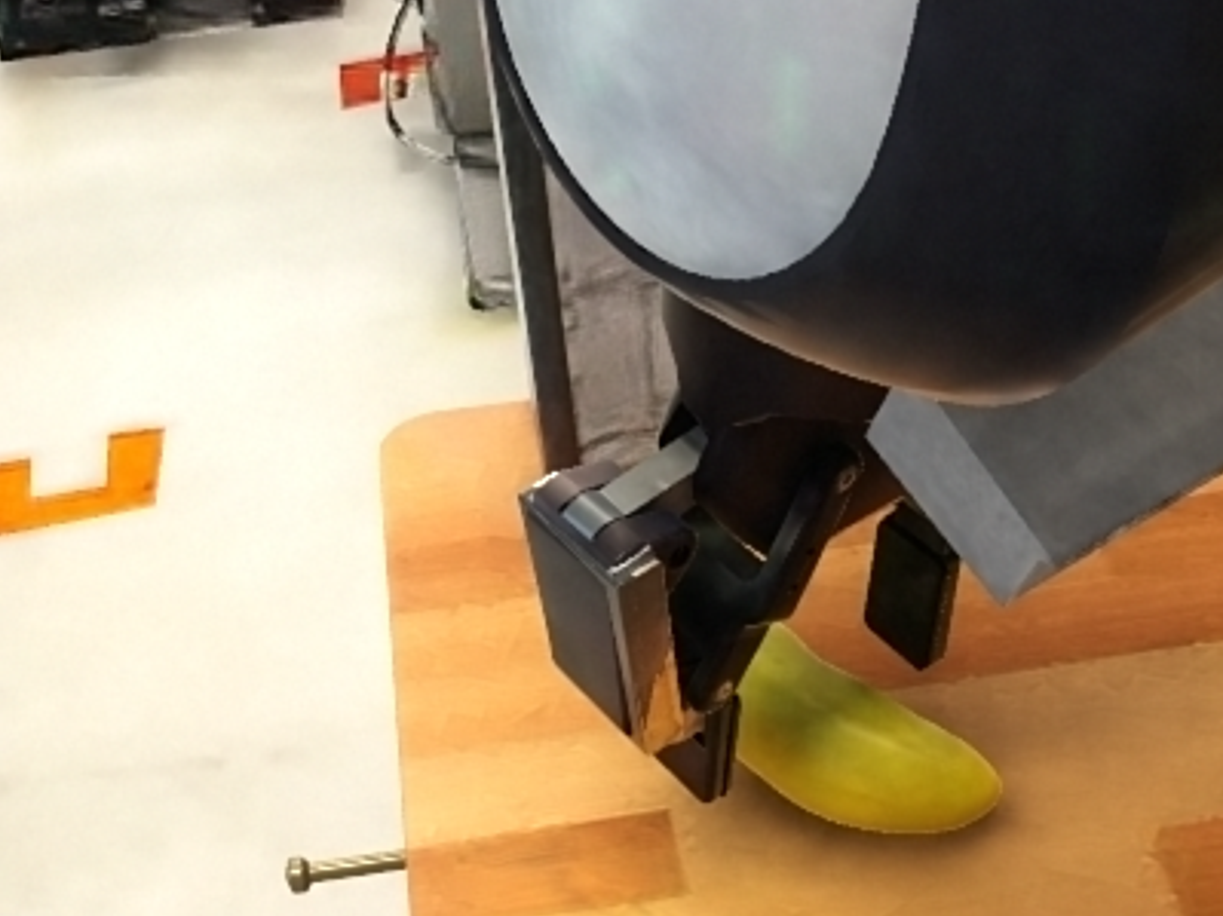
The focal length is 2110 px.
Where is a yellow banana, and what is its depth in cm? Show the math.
Location: (902, 776)
Endpoints: (818, 814), (891, 701)
Size in pixels = √((891 - 818)² + (814 - 701)²) = 135 px
Physical size ≈ 3.2 cm
Depth = focal length · physical size / size in pixels = 2110 · 3.2 / 135 = 50.0 cm
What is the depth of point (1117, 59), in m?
0.18
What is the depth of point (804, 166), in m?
0.19
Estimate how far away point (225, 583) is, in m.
1.56
